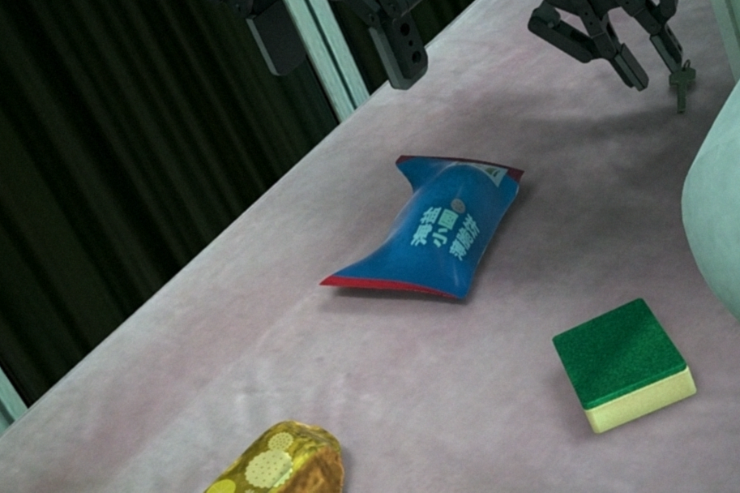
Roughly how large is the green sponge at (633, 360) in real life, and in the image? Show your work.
Physical size ≈ 6.9 cm
Opposite edges: (573, 388), (673, 343)
Size in the image = √((673 - 573)² + (388 - 343)²) = 110 px
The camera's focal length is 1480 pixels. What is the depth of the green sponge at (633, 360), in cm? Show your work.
Depth = focal length · physical size / size in the image = 1480 · 6.9 / 110 = 92.8 cm
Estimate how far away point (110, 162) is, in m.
1.71
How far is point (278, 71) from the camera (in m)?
0.79
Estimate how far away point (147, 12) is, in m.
1.69
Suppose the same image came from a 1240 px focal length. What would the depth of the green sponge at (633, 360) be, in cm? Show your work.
Depth = focal length · physical size / size in the image = 1240 · 6.9 / 110 = 77.8 cm
